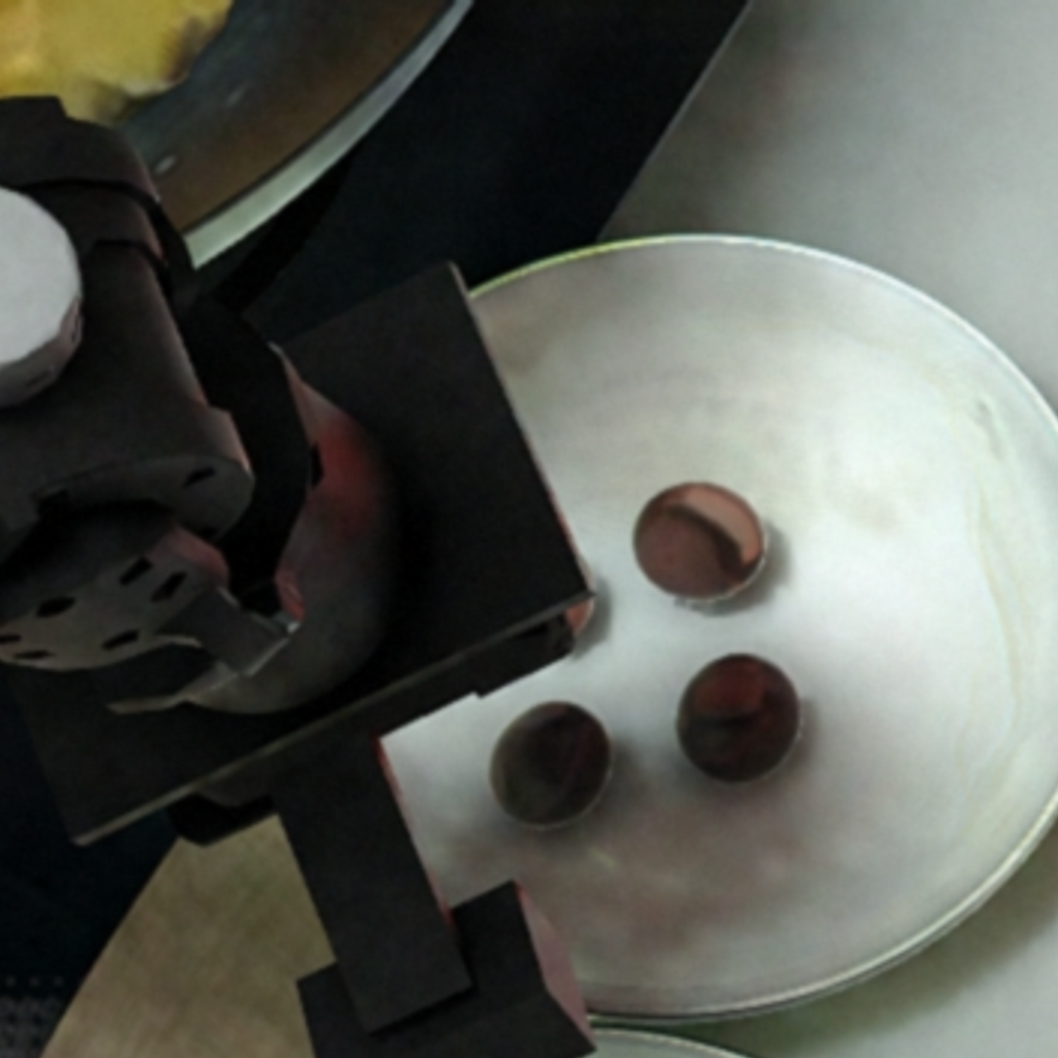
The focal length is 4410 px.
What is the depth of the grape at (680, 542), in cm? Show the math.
Physical size: about 2.8 cm
Edges: (633, 542), (766, 542)
Apparent size = 766 - 633 = 133 px
Distance = focal length * physical size / apparent size = 4410 * 2.8 / 133 = 92.8 cm
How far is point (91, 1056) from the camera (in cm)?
93.5
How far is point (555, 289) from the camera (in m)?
0.951
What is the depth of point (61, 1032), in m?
0.938
